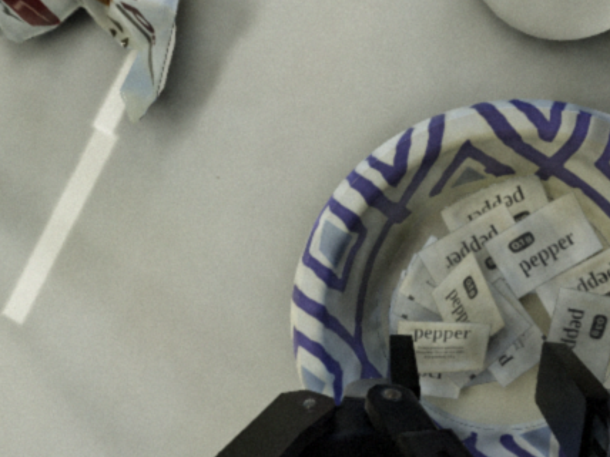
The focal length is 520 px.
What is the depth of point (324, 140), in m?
0.204
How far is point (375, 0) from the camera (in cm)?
19.6
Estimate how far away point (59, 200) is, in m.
0.212
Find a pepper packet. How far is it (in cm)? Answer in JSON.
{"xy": [461, 296], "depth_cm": 19.5}
